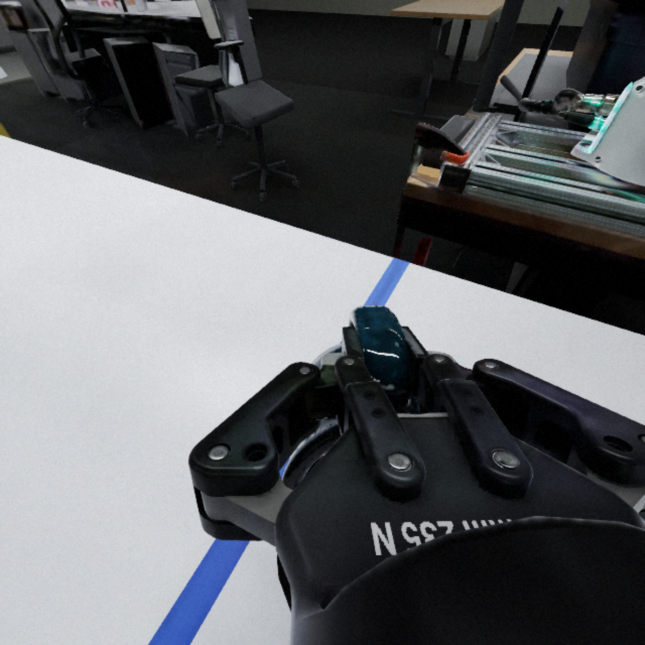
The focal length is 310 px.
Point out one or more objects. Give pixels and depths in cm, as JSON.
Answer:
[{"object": "dark grey chair", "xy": [269, 104], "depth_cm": 169.2}]

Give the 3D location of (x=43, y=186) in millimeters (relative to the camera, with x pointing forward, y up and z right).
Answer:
(594, 261, -536)

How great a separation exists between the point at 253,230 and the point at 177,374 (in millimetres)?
266

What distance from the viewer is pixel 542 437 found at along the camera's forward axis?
4.38 inches

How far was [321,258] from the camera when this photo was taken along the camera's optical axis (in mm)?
447

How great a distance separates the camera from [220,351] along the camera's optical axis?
34.5 centimetres

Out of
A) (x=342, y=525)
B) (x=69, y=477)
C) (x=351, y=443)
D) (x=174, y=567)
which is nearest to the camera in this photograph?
(x=342, y=525)

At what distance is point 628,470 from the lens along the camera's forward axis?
79mm

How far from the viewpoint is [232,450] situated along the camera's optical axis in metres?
0.08

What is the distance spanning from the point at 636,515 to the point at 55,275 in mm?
580

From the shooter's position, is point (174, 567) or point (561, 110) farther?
point (561, 110)

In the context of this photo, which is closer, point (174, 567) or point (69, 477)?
point (174, 567)

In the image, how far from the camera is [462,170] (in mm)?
472

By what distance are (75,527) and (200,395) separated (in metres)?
0.13

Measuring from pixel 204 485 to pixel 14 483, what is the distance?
31.0 cm

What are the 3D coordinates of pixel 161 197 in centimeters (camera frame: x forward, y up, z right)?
(56.4, 22.9, -29.4)

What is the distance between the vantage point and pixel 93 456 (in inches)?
10.82

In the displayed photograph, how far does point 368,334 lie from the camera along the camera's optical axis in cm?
15.6
